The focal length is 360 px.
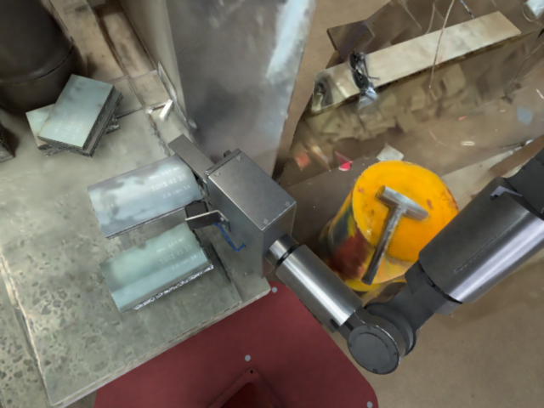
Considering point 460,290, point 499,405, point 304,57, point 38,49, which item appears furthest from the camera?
point 304,57

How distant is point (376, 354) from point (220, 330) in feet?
1.723

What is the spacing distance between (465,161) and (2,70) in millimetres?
1443

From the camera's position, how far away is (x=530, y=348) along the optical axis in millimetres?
1168

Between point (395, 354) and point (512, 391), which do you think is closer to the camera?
point (395, 354)

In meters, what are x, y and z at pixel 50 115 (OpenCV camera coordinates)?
(-0.317, -0.127, 0.519)

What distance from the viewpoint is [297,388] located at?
30.17 inches

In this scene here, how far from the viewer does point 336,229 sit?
108.6 centimetres

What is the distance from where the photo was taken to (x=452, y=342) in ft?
3.768

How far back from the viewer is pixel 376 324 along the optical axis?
329mm

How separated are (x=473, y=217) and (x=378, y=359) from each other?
15.2cm

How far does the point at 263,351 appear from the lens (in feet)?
2.578

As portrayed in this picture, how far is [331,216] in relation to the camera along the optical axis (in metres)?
1.260

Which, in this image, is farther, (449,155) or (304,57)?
(304,57)

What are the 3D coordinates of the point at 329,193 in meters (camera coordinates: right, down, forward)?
(0.205, -0.038, 1.292)

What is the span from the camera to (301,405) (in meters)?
0.755

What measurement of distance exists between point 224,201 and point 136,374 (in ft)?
1.892
